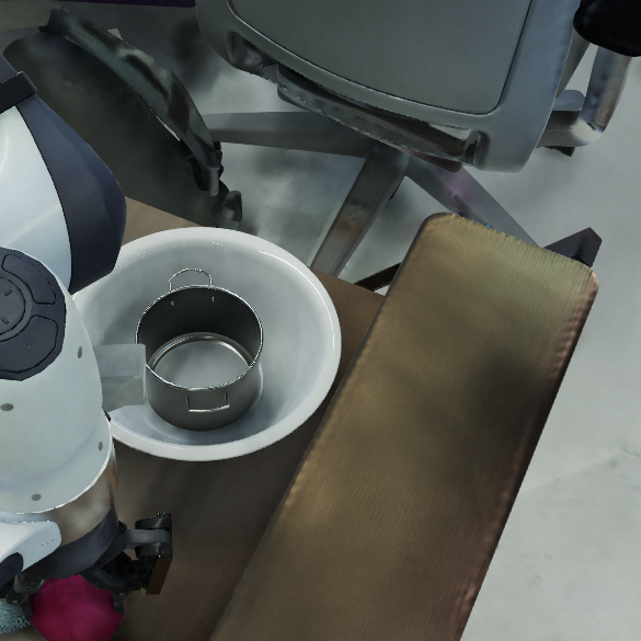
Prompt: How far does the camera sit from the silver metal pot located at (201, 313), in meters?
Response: 1.030

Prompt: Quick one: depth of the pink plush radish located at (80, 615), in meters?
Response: 0.878

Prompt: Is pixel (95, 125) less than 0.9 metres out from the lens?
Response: No

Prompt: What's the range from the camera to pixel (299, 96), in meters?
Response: 1.739

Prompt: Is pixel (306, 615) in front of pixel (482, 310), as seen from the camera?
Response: Yes

